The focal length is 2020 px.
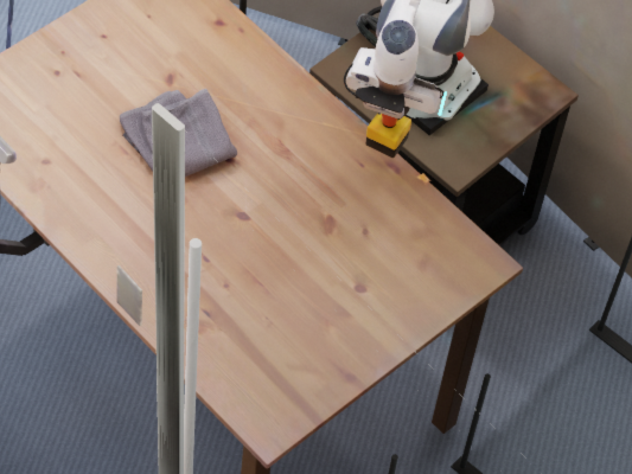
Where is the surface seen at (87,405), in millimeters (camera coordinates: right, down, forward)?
(-561, 414, 4946)

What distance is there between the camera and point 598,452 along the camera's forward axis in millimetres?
4975

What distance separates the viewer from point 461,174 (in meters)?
4.702

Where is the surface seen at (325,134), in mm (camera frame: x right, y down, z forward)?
(21, -230, 4537)

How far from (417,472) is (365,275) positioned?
2.524ft

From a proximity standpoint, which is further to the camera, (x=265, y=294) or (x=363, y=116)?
(x=363, y=116)

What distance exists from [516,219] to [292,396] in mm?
1273

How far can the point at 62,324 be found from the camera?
5.072 m

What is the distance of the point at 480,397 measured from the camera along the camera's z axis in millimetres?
4627

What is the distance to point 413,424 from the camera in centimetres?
498.1

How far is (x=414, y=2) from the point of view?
4113 mm

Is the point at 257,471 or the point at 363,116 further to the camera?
the point at 363,116

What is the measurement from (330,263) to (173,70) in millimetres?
624

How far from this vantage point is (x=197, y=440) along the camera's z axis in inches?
193.47

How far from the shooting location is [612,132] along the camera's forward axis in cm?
497.7

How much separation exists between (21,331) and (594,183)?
1498 millimetres

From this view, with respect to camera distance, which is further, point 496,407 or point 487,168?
point 496,407

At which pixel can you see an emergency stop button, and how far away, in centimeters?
(383, 132), 436.6 centimeters
